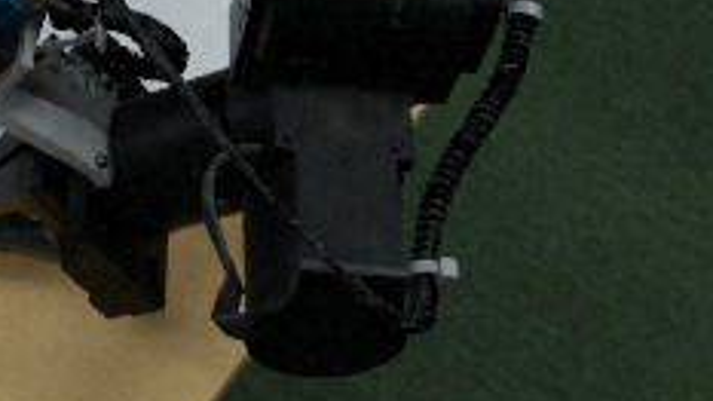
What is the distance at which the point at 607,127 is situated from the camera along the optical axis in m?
1.58

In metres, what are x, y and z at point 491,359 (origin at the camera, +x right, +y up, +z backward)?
(0.131, -0.156, -1.350)

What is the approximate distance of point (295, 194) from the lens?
0.46 m

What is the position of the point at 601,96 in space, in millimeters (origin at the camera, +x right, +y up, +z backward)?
(283, 121, -1610)

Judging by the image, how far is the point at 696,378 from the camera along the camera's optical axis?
1397 millimetres

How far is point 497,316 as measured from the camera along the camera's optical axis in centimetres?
138.3

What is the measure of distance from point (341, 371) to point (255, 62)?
0.12 metres

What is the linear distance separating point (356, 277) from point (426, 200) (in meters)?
0.04

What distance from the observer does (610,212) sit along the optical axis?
1504 mm

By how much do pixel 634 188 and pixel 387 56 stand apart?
1.12 meters

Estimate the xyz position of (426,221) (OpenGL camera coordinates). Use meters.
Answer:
(0.023, -0.007, -0.457)

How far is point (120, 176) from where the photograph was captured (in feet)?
1.71

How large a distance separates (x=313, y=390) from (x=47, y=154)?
78.3 centimetres

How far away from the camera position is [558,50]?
5.381ft

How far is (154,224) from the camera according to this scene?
53.1cm

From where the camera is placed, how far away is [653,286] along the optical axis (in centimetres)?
145.6

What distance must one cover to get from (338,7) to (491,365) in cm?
94.2
